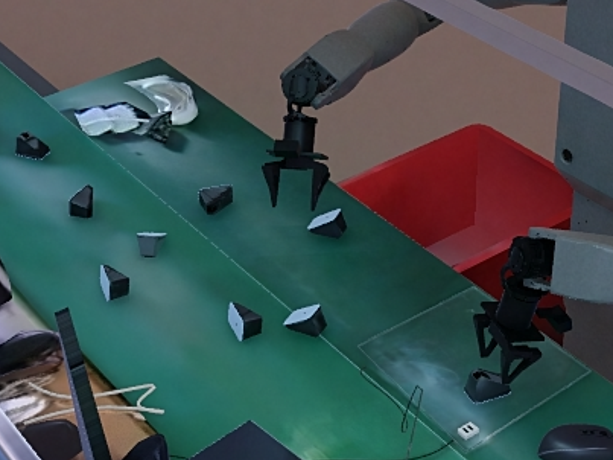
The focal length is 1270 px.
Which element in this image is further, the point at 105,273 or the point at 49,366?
the point at 105,273

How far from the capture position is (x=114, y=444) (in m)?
2.013

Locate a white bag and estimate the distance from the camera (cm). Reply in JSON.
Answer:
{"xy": [183, 98], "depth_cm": 285.8}

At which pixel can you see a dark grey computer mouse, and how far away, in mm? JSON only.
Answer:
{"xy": [584, 447], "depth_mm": 1950}

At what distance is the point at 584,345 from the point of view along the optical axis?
246.2 centimetres

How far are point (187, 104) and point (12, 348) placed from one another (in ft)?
2.926

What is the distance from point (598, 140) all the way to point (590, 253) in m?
0.316

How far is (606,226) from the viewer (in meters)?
2.283

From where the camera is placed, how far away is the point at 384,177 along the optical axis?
9.683 ft

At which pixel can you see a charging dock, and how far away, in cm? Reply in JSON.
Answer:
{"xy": [485, 383], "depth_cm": 206.7}

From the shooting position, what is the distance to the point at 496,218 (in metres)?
3.148

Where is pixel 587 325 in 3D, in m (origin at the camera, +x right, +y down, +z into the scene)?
(0.538, 0.182, 2.431)

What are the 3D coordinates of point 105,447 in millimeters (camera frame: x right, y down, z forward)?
(-248, 268, 1567)

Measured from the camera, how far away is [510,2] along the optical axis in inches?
92.63

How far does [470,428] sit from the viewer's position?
79.63 inches

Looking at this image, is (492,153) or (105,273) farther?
(492,153)

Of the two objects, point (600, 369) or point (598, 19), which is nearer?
point (598, 19)

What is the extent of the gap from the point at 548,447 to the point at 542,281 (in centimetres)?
25.6

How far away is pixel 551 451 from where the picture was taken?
6.425ft

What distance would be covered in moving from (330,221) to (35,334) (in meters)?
0.607
